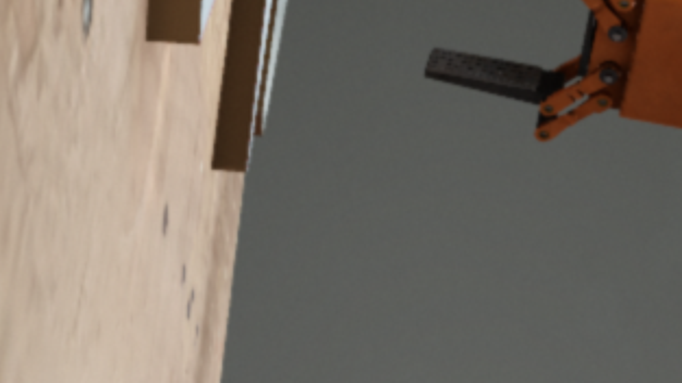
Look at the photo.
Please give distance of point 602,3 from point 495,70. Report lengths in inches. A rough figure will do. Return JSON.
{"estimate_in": 3}
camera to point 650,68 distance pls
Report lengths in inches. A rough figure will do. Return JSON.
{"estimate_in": 34}
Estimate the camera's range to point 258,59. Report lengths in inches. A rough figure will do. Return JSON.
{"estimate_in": 30}
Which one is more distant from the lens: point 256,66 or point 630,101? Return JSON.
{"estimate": "point 630,101"}
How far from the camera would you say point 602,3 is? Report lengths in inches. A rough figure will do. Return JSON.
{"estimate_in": 34}
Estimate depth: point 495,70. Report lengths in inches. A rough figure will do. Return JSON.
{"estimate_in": 36}
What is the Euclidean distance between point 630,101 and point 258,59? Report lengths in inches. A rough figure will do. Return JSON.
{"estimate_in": 9}
